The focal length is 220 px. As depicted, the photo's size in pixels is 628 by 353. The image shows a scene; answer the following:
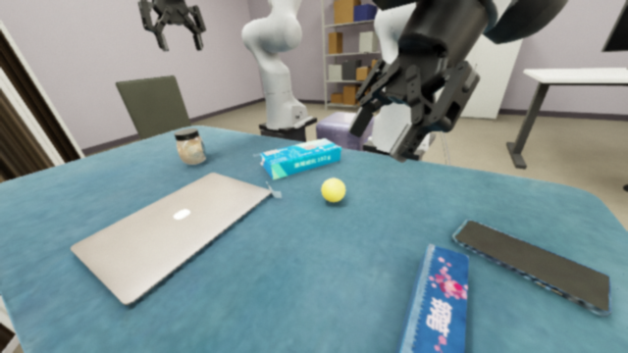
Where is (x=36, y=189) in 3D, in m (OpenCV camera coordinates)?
(-0.764, 0.036, 0.616)

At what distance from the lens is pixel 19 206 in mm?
545

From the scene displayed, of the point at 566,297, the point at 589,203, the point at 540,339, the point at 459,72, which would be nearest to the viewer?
the point at 459,72

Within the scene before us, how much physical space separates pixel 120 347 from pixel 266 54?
875 mm

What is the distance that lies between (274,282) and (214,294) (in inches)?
3.26

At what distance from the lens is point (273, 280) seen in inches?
12.74

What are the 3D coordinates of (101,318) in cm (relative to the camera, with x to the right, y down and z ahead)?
(-27.7, 18.5, 29.1)

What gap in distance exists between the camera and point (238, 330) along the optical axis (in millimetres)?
268

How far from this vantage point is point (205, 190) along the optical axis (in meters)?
0.530

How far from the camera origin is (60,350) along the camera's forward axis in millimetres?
261

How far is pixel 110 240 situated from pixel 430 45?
566 millimetres

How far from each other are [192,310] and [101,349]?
97 mm

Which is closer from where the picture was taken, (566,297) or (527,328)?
(527,328)

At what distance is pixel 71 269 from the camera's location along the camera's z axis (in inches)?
14.38

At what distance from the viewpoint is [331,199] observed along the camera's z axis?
1.506 feet

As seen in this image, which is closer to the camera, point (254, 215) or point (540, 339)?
point (540, 339)

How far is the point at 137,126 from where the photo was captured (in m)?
1.414

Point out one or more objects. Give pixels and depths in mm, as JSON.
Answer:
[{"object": "jar", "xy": [197, 147], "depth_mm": 662}, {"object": "silver laptop", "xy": [132, 268], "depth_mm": 345}, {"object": "blue box", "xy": [443, 312], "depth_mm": 238}, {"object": "yellow ball", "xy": [338, 188], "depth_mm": 452}]
